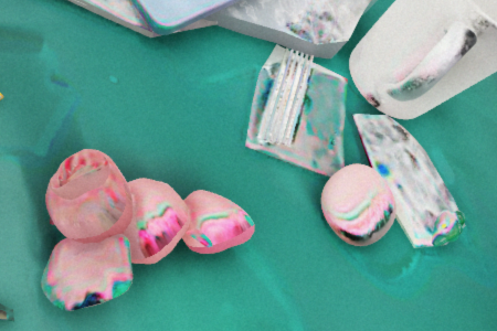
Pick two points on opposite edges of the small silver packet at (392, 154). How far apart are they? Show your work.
Real size ≈ 8.6 cm
Endpoints: (369, 114), (434, 224)
Size in the image = sqrt((434 - 369)^2 + (224 - 114)^2) = 128 px
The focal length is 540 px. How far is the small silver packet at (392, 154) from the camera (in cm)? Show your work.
Depth = focal length * real size / size in the image = 540 * 8.6 / 128 = 36.3 cm
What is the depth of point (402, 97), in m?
0.329
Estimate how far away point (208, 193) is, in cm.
28.0
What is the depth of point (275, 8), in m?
0.375
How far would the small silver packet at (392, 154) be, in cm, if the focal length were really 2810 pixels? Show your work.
Depth = focal length * real size / size in the image = 2810 * 8.6 / 128 = 188.8 cm
